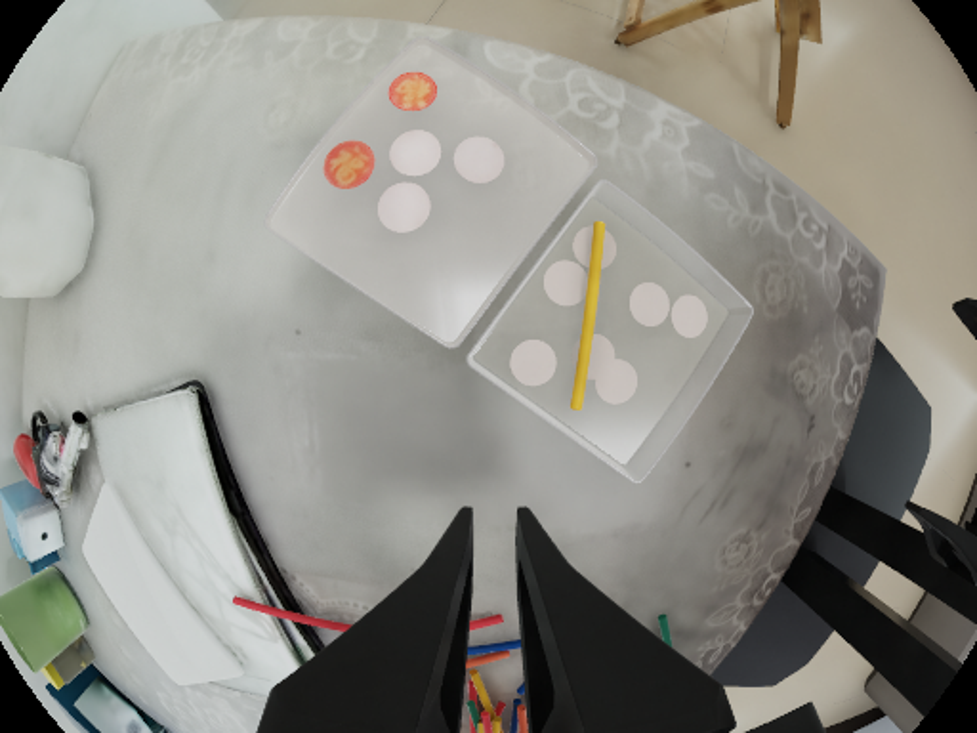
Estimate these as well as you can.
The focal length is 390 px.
the translucent plastic box at [376, 195] depth (from camera)	0.13 meters
the black tablet at [270, 567] depth along approach from fingertips	0.03 meters
the black tablet at [270, 567] side relative to gripper (left/right)	left
up/down move to align with the toy revolver (tool frame)	0.03 meters down
required lateral move for the translucent plastic box at [376, 195]	left
the toy revolver along-axis distance ahead of gripper	0.03 meters
the yellow stick at [579, 394] offset from gripper (L/R)	0.03 meters to the right
the toy revolver offset left or right of the fingertips	0.30 meters to the left
